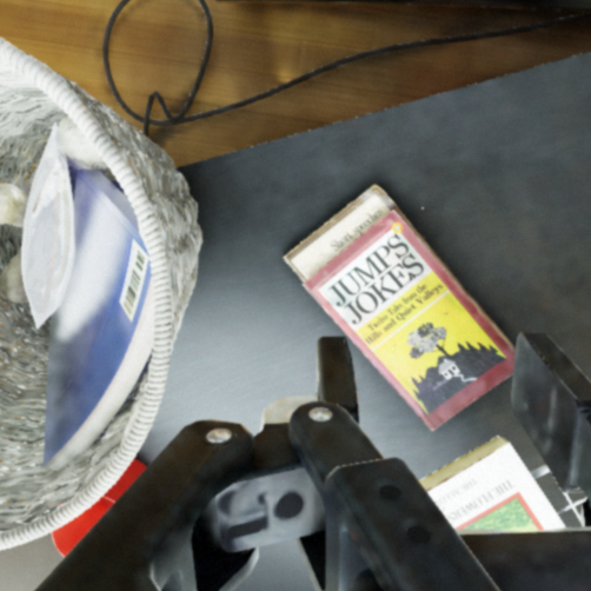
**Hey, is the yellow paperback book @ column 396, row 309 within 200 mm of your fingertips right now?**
no

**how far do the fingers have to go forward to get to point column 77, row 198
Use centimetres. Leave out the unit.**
35.2

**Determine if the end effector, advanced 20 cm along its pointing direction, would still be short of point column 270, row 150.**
yes

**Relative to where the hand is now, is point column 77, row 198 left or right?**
left

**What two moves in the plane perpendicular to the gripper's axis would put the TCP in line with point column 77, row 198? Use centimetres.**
20.8 to the left, 2.1 down

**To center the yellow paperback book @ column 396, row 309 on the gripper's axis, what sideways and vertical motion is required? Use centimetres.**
4.9 to the right, 12.2 down

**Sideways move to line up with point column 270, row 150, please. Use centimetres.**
6.0 to the left

